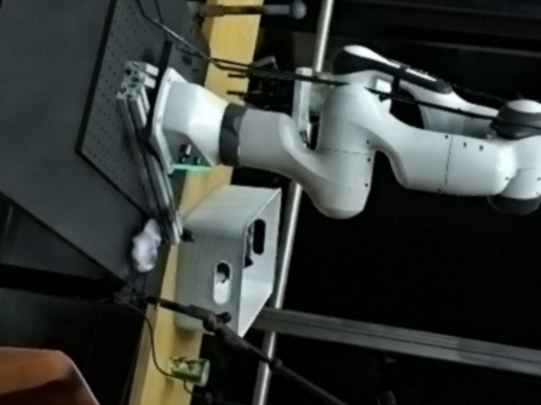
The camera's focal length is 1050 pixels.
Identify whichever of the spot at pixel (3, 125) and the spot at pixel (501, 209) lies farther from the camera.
the spot at pixel (501, 209)
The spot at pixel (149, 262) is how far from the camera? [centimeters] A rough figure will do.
206 cm
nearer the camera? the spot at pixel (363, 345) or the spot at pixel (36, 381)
the spot at pixel (36, 381)
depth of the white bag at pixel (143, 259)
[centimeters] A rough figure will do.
203 cm
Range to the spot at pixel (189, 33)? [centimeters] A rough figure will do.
225 cm
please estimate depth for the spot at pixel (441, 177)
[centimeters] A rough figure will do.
189 cm
